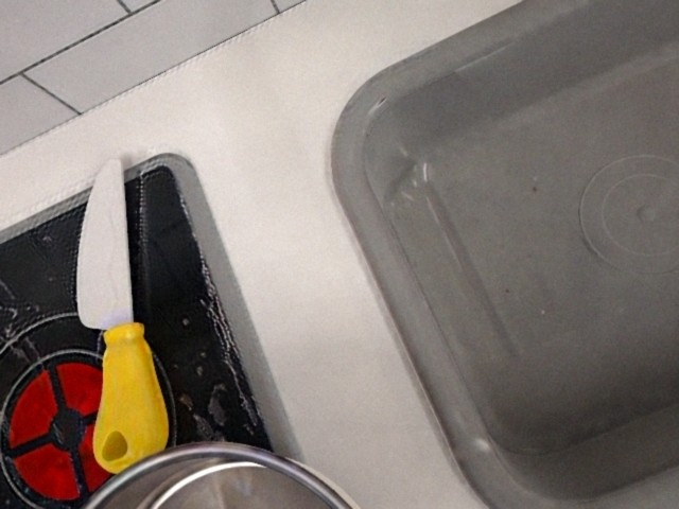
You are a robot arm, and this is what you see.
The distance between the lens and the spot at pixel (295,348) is 0.207 meters.
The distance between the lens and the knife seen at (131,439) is 0.187 meters.
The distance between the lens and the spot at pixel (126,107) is 0.241 meters.
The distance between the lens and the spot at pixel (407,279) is 0.199 meters.
